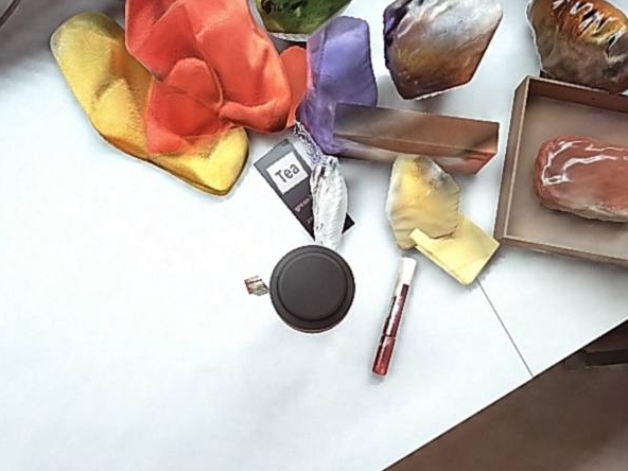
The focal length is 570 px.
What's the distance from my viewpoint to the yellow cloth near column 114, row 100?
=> Looks like 672 mm.
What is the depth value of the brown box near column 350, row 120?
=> Roughly 607 mm from the viewpoint.
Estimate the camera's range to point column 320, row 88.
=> It's about 630 mm away.
